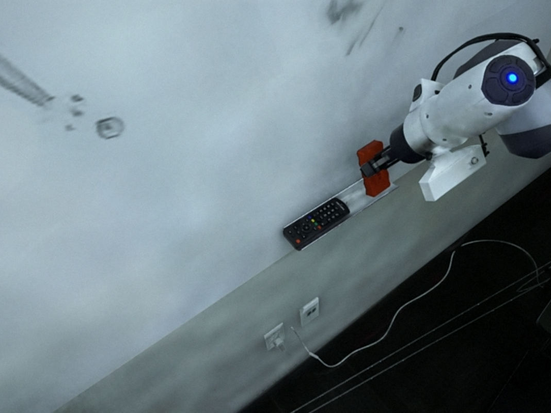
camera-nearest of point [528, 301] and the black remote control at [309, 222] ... the black remote control at [309, 222]
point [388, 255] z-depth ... 1.47 metres
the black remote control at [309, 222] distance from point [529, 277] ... 1.40 metres
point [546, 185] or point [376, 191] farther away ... point [546, 185]
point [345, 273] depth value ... 1.33 metres
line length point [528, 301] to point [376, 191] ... 1.29 metres
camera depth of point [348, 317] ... 1.60 metres
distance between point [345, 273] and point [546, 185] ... 1.47 metres
